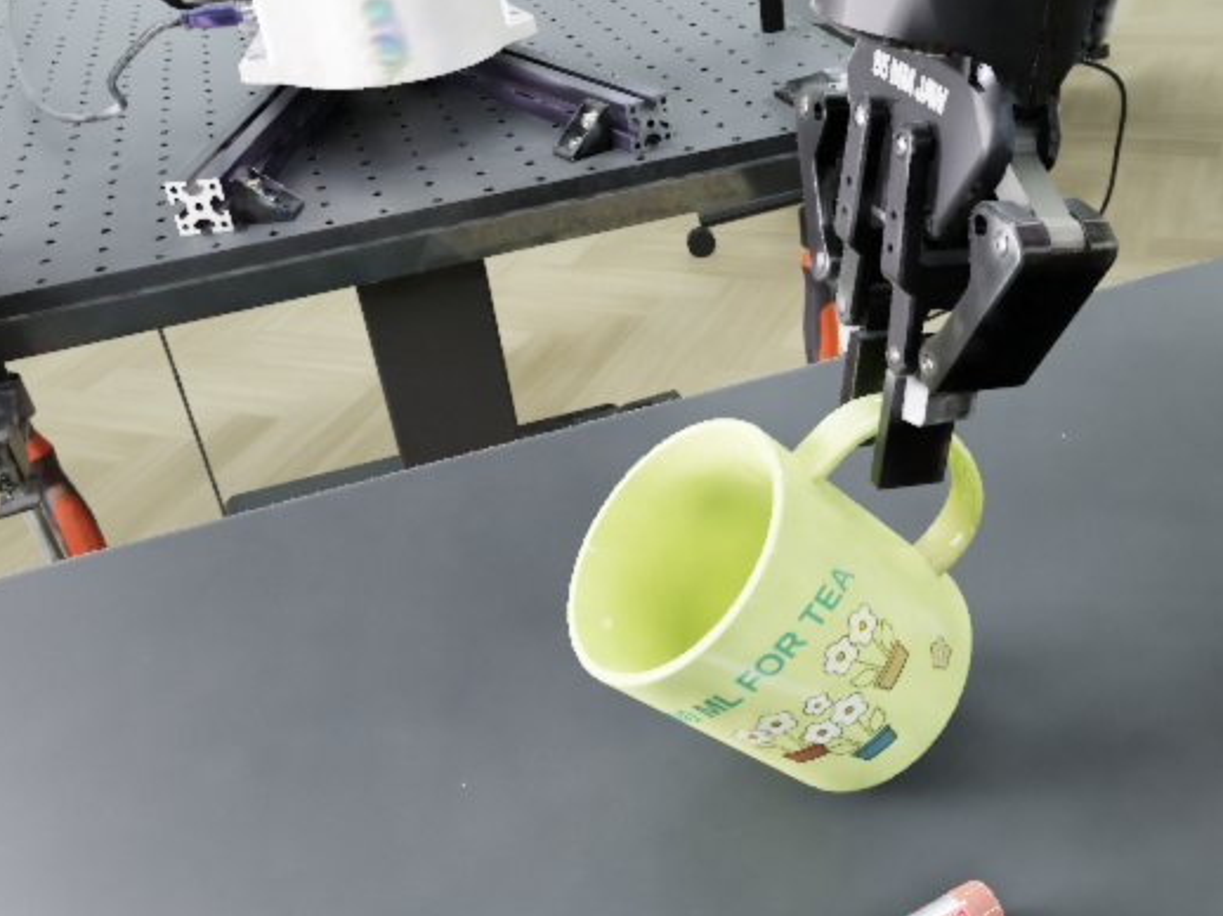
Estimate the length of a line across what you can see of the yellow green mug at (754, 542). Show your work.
Physical span ~ 12.0 cm
Edge pixels: (623, 477), (970, 650)
Span in the image = sqrt((970 - 623)**2 + (650 - 477)**2) = 388 px
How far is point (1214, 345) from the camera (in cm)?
66.3
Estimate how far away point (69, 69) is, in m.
1.093
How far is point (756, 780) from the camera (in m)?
0.445
